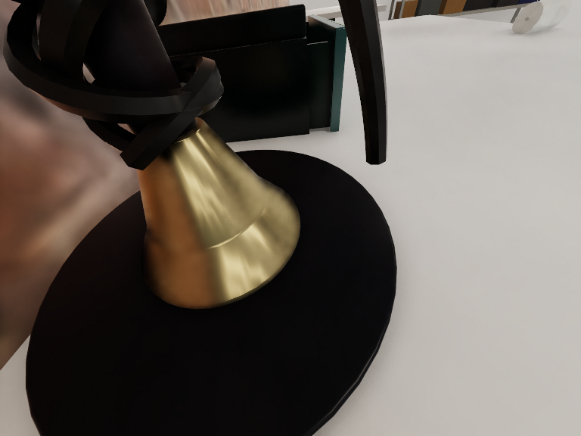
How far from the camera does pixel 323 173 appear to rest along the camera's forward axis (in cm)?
10.0

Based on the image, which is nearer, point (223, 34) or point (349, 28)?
point (349, 28)

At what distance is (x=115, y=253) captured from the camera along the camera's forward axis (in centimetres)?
7.9

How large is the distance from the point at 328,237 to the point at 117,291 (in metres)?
0.077

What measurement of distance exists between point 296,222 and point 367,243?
27 millimetres

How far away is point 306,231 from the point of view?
0.076 m

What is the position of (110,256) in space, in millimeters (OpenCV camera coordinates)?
(-73, 15, 78)

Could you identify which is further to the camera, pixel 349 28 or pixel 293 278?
pixel 293 278

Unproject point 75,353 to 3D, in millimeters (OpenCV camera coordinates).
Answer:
(-62, 39, 55)

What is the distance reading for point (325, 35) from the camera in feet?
0.531

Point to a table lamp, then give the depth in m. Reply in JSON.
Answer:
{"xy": [265, 340], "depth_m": 0.053}

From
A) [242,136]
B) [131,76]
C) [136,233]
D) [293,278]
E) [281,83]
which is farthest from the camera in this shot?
[242,136]

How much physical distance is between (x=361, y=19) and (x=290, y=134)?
148 mm

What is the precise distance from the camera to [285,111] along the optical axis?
0.163 meters

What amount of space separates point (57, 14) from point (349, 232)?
8.0 cm

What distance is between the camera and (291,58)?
137 millimetres

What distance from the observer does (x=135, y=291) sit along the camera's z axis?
0.066 metres

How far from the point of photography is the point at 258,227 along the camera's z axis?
0.061 m
